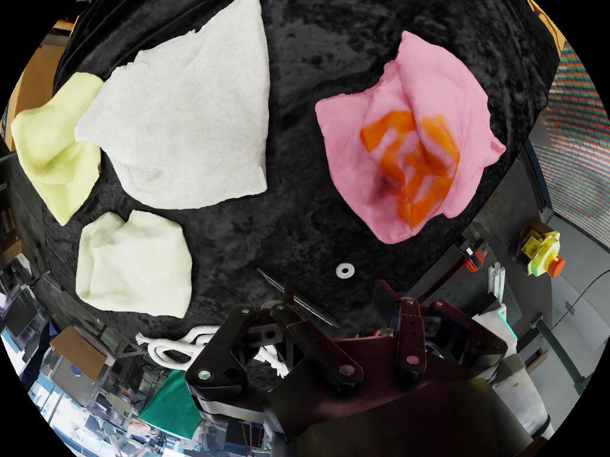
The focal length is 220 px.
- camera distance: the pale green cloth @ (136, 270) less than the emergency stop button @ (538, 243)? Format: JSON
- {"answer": true}
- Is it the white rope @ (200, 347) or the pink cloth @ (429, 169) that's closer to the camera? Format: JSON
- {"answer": "pink cloth"}
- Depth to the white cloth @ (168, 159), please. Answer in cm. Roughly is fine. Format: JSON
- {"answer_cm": 14}
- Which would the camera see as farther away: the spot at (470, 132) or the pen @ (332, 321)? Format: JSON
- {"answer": "pen @ (332, 321)"}
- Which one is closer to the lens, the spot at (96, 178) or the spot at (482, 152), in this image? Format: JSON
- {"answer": "spot at (482, 152)"}
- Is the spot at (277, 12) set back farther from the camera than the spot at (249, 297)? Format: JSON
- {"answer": false}
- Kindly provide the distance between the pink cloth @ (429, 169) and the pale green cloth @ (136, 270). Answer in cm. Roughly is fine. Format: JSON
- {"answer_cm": 29}
